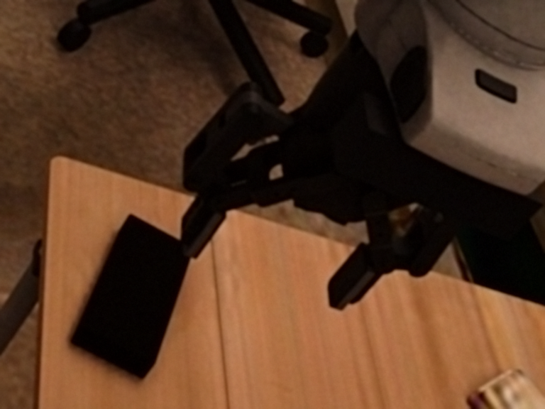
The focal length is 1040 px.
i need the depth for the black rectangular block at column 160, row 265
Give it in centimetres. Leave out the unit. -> 83
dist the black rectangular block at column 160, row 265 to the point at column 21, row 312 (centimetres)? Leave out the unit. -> 16
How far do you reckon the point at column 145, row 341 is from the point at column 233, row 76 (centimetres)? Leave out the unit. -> 126
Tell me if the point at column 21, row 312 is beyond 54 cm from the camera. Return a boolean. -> true
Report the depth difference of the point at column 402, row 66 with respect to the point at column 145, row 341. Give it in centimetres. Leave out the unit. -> -34
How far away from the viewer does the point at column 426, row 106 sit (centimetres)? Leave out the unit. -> 41
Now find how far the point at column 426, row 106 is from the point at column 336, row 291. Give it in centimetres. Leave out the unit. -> 20
